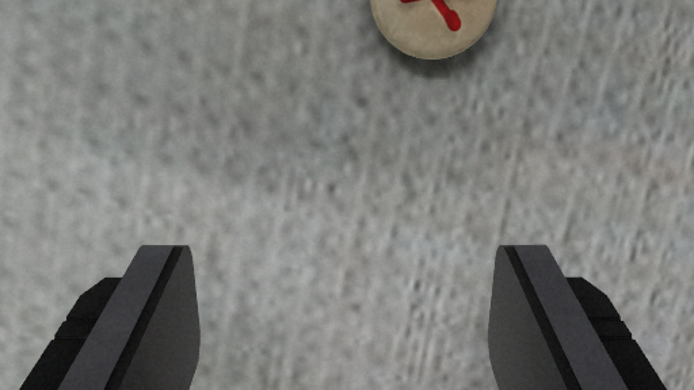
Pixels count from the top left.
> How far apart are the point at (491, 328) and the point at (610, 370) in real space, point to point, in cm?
About 3.5cm
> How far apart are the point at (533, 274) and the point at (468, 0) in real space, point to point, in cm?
About 6.4cm
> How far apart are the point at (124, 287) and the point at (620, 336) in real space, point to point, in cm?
About 6.6cm
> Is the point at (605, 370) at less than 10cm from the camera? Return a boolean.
True
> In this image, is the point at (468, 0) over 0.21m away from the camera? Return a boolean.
False
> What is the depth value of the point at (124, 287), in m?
About 0.095m
